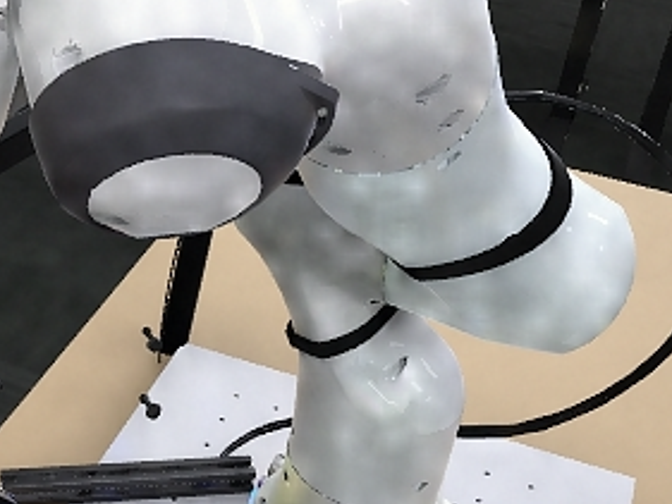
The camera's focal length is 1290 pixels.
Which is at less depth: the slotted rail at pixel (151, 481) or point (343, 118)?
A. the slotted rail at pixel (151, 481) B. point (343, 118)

B. point (343, 118)

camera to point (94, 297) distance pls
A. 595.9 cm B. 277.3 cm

B. 277.3 cm

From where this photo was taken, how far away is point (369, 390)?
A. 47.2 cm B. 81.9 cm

B. 81.9 cm

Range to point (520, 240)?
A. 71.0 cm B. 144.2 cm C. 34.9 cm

A. 71.0 cm

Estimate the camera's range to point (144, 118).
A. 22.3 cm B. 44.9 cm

B. 44.9 cm

